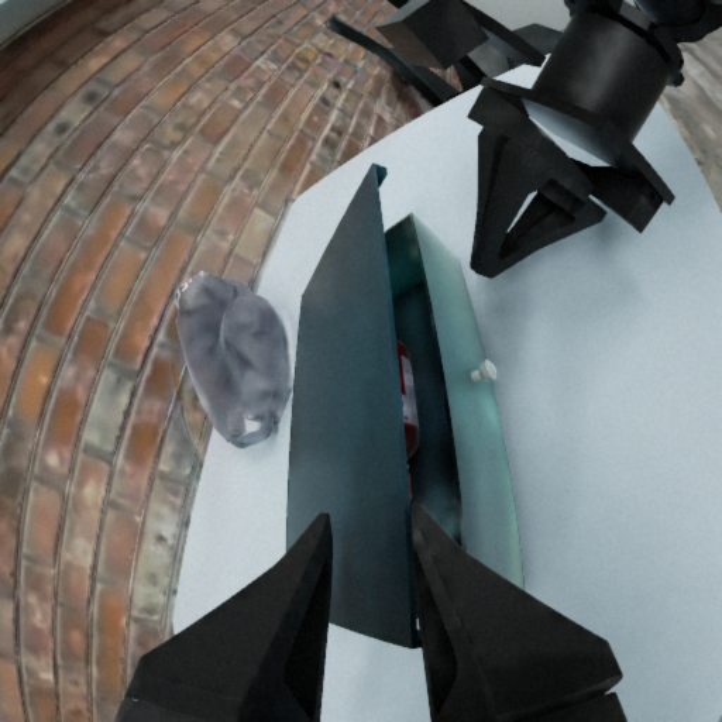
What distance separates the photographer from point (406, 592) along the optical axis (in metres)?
0.086

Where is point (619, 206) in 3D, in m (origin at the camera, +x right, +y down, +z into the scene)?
(0.117, -0.070, 0.124)

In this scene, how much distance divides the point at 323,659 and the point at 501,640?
0.065 metres

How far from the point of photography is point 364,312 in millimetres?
162

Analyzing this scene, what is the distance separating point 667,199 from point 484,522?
0.171 meters

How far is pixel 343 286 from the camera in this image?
0.658 ft

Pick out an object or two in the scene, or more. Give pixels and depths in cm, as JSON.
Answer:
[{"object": "chair", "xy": [408, 71], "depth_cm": 67.9}, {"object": "grey baseball cap", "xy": [251, 339], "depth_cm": 37.2}]

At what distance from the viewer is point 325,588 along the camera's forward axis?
89mm

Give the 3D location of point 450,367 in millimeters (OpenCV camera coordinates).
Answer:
(45, 3, 177)

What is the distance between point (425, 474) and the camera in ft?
0.732

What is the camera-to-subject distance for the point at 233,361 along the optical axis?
37.5cm

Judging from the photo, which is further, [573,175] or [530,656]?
[573,175]

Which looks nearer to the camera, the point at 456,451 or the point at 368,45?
the point at 456,451

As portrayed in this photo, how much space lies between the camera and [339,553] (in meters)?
0.131

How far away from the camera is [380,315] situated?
145mm

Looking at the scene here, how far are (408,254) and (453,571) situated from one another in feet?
0.802

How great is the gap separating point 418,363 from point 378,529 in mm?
169

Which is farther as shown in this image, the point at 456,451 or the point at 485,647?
the point at 456,451
